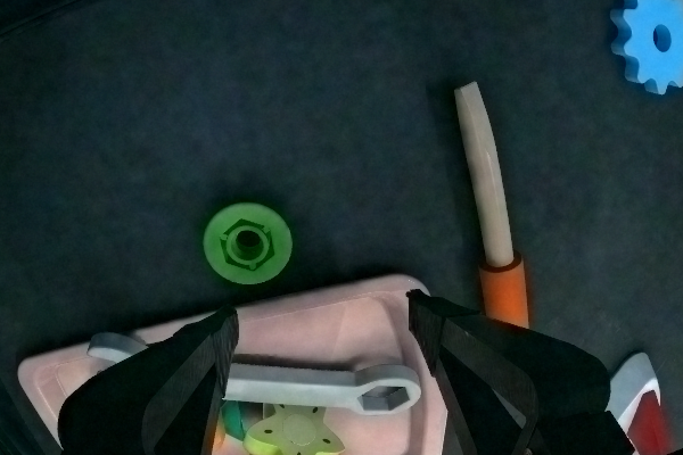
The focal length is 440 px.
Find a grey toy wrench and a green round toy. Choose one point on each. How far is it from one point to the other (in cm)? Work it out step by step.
Grey toy wrench: pixel (299, 390), depth ~ 19.8 cm
Green round toy: pixel (228, 257), depth ~ 17.1 cm
Gap in the image plane ~ 6.5 cm
Depth gap = 19.8 - 17.1 = 2.7 cm
Straight-line distance = sqrt(gap in the image plane**2 + depth gap**2) = sqrt(6.5**2 + 2.7**2) = 7.0 cm
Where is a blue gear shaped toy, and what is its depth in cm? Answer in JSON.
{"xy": [657, 59], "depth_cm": 13.8}
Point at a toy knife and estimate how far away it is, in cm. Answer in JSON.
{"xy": [507, 272], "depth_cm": 17.3}
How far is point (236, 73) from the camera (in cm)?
14.5
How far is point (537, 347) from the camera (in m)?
0.094
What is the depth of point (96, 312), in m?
0.189
